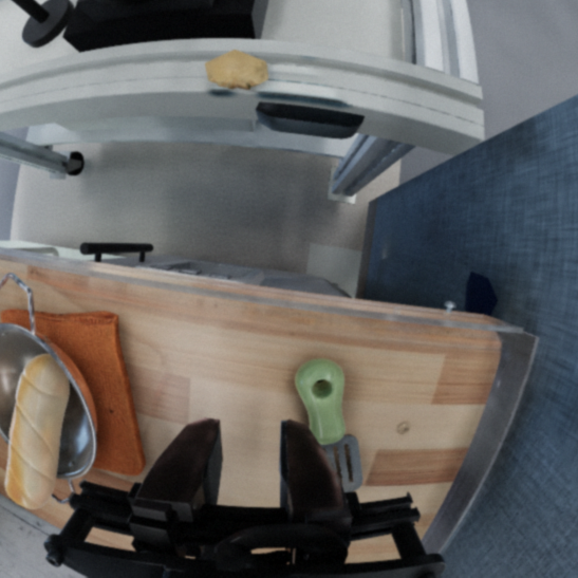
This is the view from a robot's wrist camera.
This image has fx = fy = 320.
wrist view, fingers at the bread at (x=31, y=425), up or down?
Down
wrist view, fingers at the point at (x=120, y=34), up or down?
Up
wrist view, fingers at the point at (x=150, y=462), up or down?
Down
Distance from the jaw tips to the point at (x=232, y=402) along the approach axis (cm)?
5 centimeters
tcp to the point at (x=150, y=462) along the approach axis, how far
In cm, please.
5 centimeters
